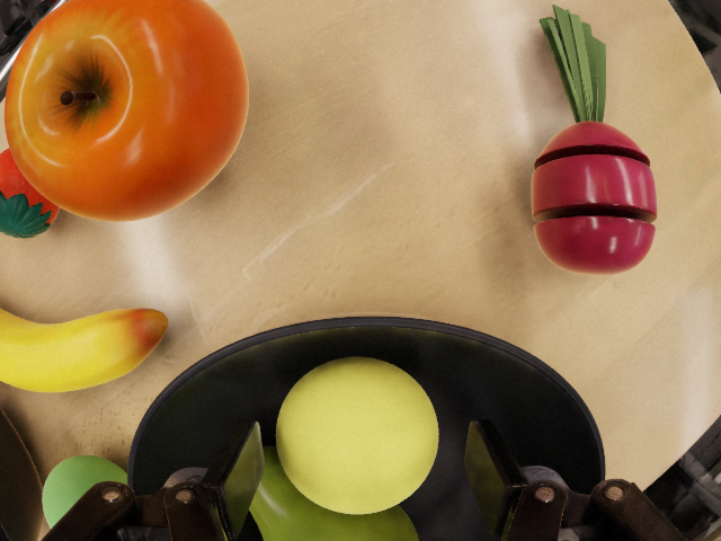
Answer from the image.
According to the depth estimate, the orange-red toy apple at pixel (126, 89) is 65 millimeters from the camera.
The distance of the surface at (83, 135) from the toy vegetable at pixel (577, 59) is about 175 millimeters.
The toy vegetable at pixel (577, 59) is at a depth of 119 millimeters.
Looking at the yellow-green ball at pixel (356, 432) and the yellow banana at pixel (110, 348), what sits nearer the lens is the yellow-green ball.
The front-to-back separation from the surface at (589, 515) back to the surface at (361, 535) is 48 millimeters.
